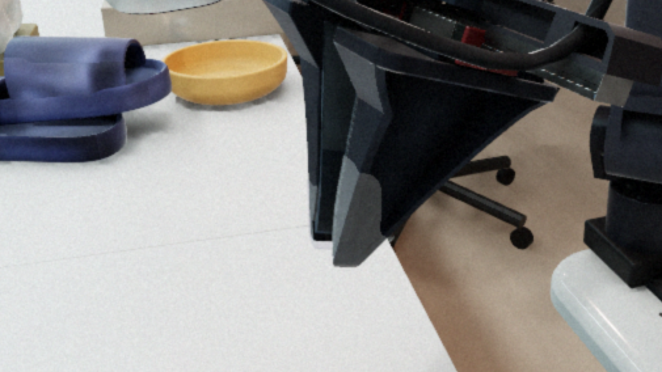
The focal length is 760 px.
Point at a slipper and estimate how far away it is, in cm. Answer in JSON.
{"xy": [92, 67], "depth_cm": 77.7}
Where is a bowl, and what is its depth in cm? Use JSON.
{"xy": [252, 68], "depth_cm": 99.7}
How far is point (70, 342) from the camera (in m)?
0.505
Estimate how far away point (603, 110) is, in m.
0.523
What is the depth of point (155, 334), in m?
0.510
